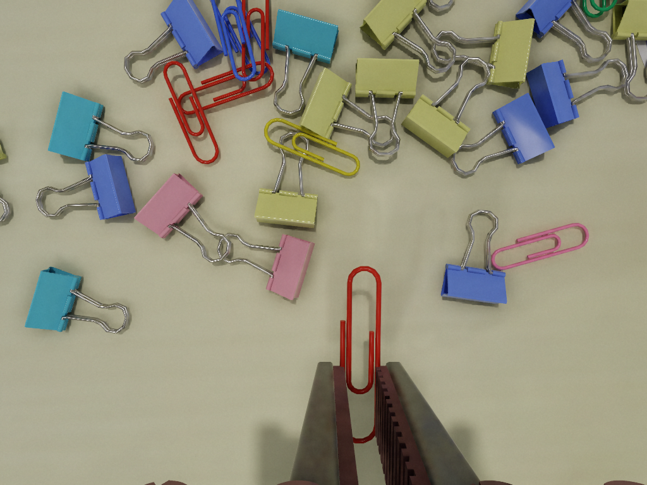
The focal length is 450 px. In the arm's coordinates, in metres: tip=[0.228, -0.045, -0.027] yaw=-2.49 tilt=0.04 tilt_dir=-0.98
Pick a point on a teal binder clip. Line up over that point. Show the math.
Teal binder clip: pixel (290, 35)
Spot straight below the gripper: (352, 362)
Gap right in the image ≈ -0.020 m
Gap up in the image ≈ 0.108 m
Image right, in the arm's axes = (cos(yaw), sin(yaw)) = (cos(-2.49), sin(-2.49)) = (-0.795, -0.606)
Image up, in the arm's axes = (-sin(yaw), cos(yaw)) = (0.606, -0.795)
Move = gap right × image right + gap up × image up = -0.020 × (-0.795, -0.606) + 0.108 × (0.606, -0.795) = (0.081, -0.074) m
New position = tip + move = (0.228, -0.045) + (0.081, -0.074) = (0.309, -0.119) m
Distance to move = √(0.081² + (-0.074)²) = 0.110 m
Already lined up (within 0.02 m)? 0.110 ≥ 0.02, so no
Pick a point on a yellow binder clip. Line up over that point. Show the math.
Yellow binder clip: pixel (400, 72)
Spot straight below the gripper: (352, 362)
Gap right in the image ≈ 0.015 m
Gap up in the image ≈ 0.095 m
Image right, in the arm's axes = (cos(yaw), sin(yaw)) = (cos(-2.49), sin(-2.49)) = (-0.795, -0.606)
Image up, in the arm's axes = (-sin(yaw), cos(yaw)) = (0.606, -0.795)
Move = gap right × image right + gap up × image up = 0.015 × (-0.795, -0.606) + 0.095 × (0.606, -0.795) = (0.046, -0.085) m
New position = tip + move = (0.228, -0.045) + (0.046, -0.085) = (0.274, -0.130) m
Distance to move = √(0.046² + (-0.085)²) = 0.097 m
Already lined up (within 0.02 m)? 0.097 ≥ 0.02, so no
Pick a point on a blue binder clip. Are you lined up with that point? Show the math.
Blue binder clip: pixel (113, 177)
Spot straight below the gripper: (352, 362)
Gap right in the image ≈ -0.076 m
Gap up in the image ≈ 0.063 m
Image right, in the arm's axes = (cos(yaw), sin(yaw)) = (cos(-2.49), sin(-2.49)) = (-0.795, -0.606)
Image up, in the arm's axes = (-sin(yaw), cos(yaw)) = (0.606, -0.795)
Move = gap right × image right + gap up × image up = -0.076 × (-0.795, -0.606) + 0.063 × (0.606, -0.795) = (0.099, -0.004) m
New position = tip + move = (0.228, -0.045) + (0.099, -0.004) = (0.327, -0.049) m
Distance to move = √(0.099² + (-0.004)²) = 0.099 m
Lined up (within 0.02 m)? 0.099 ≥ 0.02, so no
